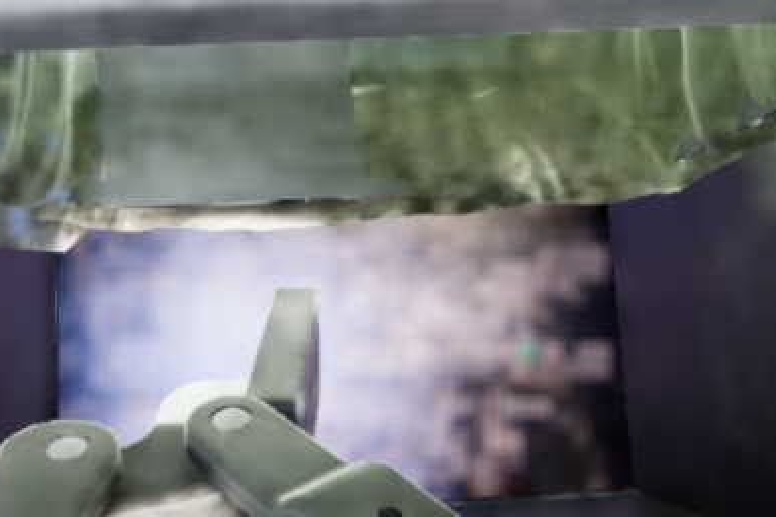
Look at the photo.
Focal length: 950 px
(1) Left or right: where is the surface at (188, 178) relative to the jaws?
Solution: Left.
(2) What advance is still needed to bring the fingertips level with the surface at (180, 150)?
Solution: 325 mm.
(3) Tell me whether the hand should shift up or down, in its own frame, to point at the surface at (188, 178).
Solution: Down.
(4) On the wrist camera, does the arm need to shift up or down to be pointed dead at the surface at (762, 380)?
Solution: Down.
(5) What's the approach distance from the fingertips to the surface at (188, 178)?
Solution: 319 mm.
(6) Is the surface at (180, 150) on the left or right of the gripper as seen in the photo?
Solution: Left.
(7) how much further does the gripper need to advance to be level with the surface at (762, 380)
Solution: 273 mm.
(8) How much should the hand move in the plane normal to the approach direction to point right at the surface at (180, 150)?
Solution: Left 140 mm, then down 72 mm.
